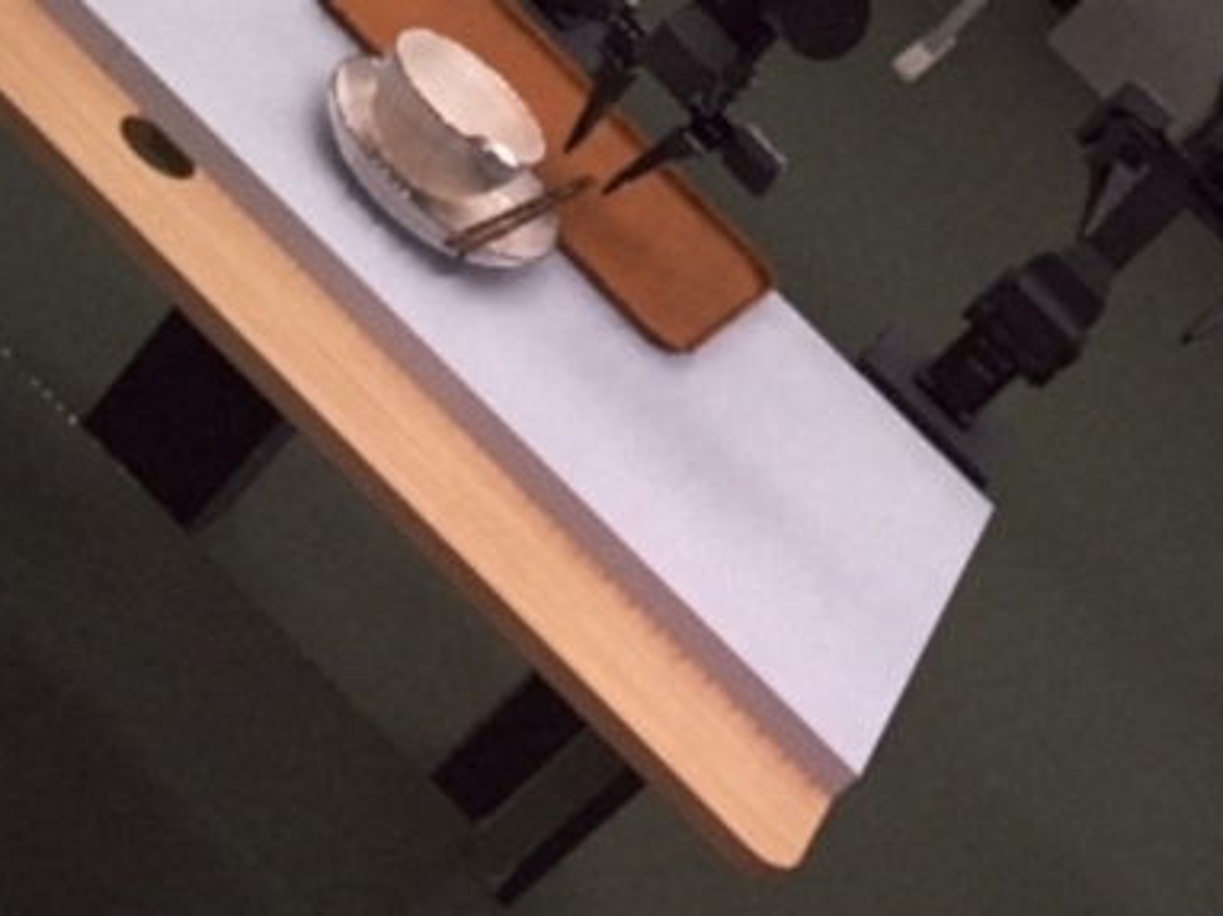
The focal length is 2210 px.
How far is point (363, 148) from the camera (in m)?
1.337
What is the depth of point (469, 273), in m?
1.391
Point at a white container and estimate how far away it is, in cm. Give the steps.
Location: (411, 129)
Edge pixels: (381, 64), (502, 185)
Span in the image = √((502 − 381)² + (185 − 64)²) = 171 px
Real span ≈ 10.5 cm
Depth = focal length × real span ÷ span in the image = 2210 × 10.5 ÷ 171 = 135.7 cm
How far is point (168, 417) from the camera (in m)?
2.014
